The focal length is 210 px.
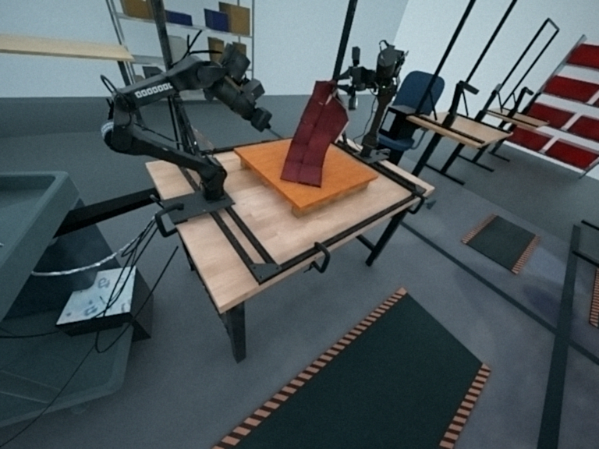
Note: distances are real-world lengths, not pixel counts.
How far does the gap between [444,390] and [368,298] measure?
58.4cm

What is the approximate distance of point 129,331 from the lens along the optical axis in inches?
36.94

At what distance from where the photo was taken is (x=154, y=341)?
108.9 centimetres

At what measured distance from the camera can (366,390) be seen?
1075 mm

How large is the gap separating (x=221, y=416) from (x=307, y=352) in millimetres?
469

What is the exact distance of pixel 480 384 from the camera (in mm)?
1178

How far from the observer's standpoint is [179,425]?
35.05 inches

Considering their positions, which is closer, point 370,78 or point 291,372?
point 370,78

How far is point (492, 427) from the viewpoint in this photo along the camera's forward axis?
1.05 m

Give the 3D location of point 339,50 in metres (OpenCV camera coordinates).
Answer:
(0.216, -0.936, 1.148)

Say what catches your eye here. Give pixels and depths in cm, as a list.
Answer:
- board (341, 168): 99.4 cm

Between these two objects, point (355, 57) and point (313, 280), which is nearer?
point (355, 57)

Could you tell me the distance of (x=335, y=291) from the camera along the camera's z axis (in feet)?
4.80

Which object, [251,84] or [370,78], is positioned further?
[370,78]

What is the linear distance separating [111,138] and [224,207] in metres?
0.35

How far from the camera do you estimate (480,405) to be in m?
1.11

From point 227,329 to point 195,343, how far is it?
249 millimetres

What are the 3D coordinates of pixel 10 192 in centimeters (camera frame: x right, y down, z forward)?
(-86.5, -9.7, 64.0)
